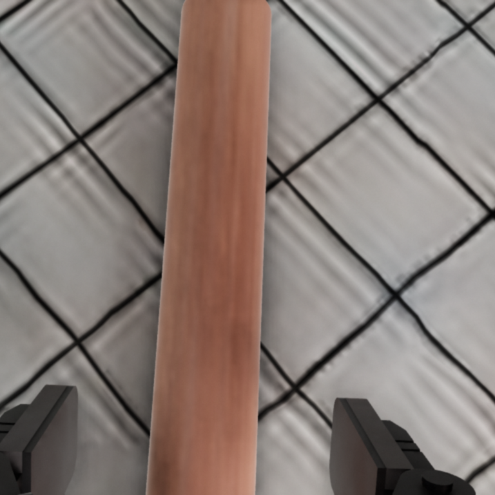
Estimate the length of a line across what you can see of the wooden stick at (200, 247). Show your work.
True size ≈ 2.5 cm
Edge pixels: (164, 246), (263, 249)
Size in the image = √((263 − 164)² + (249 − 246)²) = 99 px
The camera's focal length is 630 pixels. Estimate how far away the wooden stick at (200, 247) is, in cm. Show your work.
Distance from the camera = focal length × true size ÷ size in the image = 630 × 2.5 ÷ 99 = 15.9 cm
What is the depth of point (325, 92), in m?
0.19
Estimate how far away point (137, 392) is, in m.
0.17
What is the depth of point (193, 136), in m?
0.16
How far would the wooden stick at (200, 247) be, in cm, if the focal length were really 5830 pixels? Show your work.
Distance from the camera = focal length × true size ÷ size in the image = 5830 × 2.5 ÷ 99 = 147.2 cm
